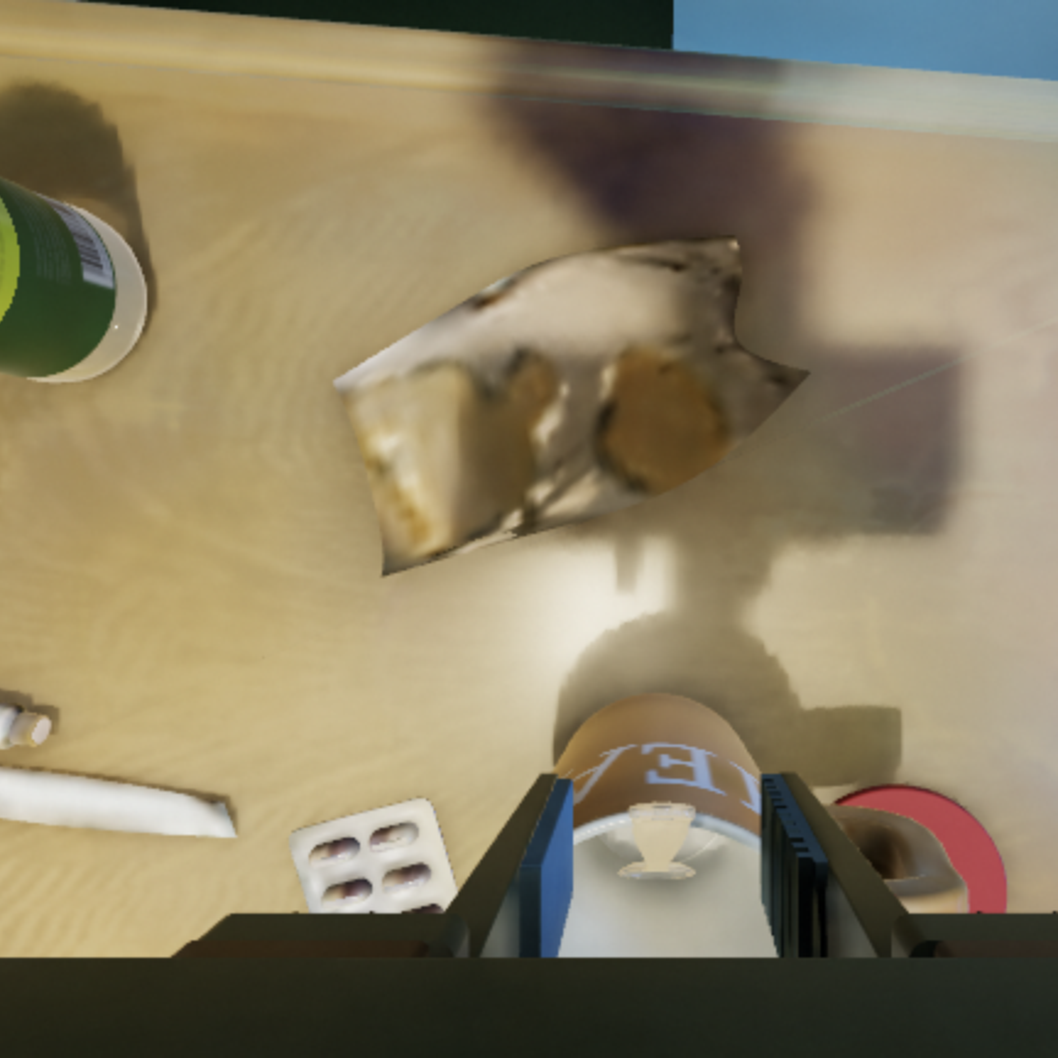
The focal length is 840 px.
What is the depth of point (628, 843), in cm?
32.1
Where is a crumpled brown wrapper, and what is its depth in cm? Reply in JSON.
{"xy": [630, 385], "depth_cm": 28.9}
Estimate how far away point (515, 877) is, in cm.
11.5
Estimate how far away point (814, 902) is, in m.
0.119
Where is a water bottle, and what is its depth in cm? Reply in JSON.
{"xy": [8, 253], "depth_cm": 24.0}
